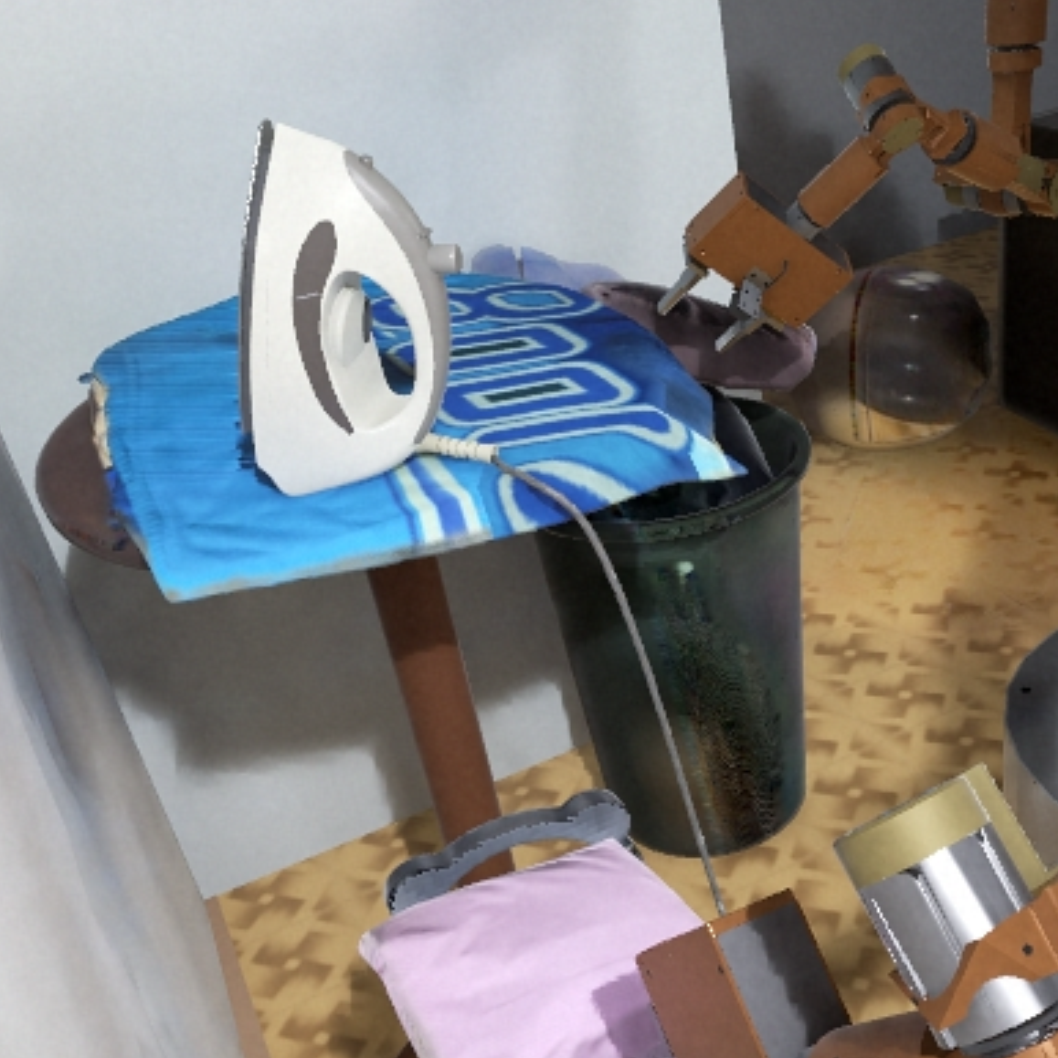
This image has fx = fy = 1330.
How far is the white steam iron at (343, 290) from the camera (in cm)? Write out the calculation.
True size ≈ 22.8 cm
Edges: (317, 137), (375, 474)
Size in the image = √((375 - 317)² + (474 - 137)²) = 342 px
Depth = focal length · true size / size in the image = 1330 · 22.8 / 342 = 88.7 cm
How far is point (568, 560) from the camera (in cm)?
165.9
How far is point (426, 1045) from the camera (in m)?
0.730
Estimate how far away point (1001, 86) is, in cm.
147.8
